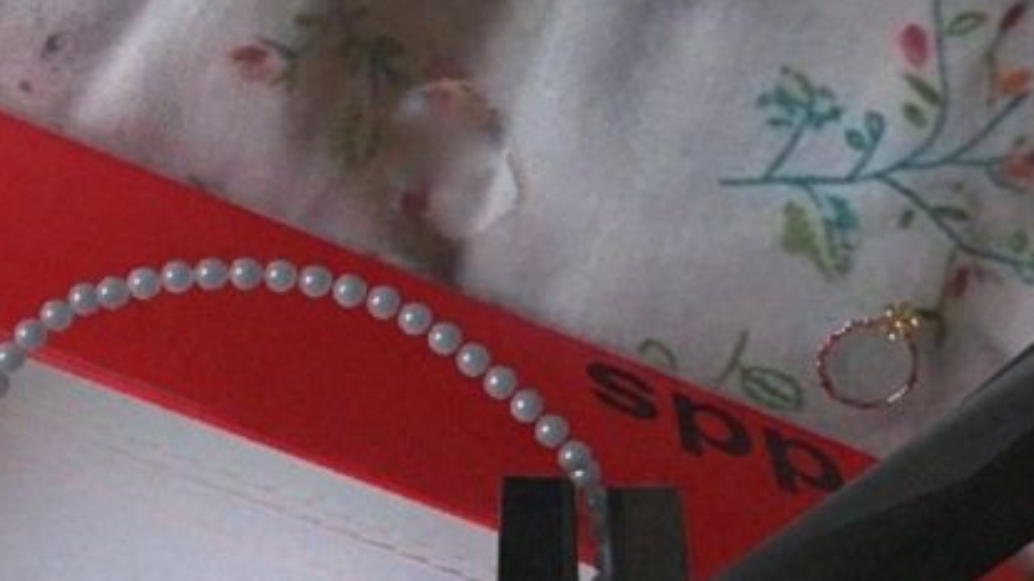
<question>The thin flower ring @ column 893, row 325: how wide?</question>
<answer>Somewhere near 1.4 cm.</answer>
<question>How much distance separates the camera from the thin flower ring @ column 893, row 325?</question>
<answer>Roughly 29.2 cm from the viewpoint.</answer>
